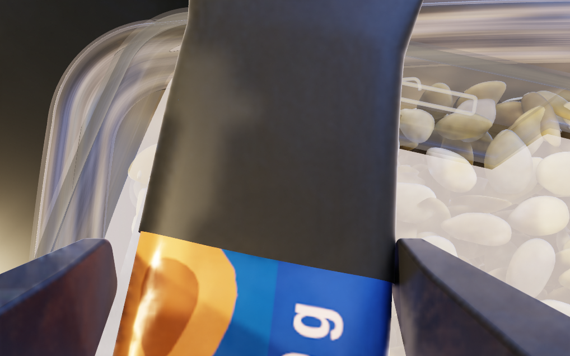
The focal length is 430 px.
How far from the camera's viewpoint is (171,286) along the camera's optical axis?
6.7 cm

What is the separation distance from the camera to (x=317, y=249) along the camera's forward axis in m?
0.068

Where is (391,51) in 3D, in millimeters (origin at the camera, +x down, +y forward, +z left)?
(-23, 77, -19)

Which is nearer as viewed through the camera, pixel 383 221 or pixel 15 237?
pixel 383 221

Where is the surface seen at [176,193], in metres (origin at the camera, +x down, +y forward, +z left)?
(0.003, 0.071, 0.018)

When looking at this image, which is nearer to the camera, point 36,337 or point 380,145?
point 36,337

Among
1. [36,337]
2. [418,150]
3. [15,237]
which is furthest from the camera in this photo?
[15,237]

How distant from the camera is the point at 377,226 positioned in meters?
0.070

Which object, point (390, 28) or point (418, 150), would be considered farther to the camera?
point (418, 150)

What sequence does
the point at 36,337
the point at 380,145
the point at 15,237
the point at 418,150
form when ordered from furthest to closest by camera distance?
the point at 15,237
the point at 418,150
the point at 380,145
the point at 36,337

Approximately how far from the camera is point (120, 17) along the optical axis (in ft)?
0.653

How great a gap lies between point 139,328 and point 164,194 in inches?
0.83

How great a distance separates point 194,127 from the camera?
7.3 cm

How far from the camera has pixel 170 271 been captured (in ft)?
0.223

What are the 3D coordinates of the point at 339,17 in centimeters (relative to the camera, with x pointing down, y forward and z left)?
(-2.9, 7.8, -1.0)

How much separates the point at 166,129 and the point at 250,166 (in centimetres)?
1.7

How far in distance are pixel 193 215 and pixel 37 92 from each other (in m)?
0.160

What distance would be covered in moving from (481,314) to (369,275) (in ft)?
0.075

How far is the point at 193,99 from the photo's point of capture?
7.5 cm

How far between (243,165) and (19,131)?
0.520 ft

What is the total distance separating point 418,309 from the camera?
0.198 feet

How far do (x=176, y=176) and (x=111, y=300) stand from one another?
0.078 feet

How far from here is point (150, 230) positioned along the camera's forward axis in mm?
70
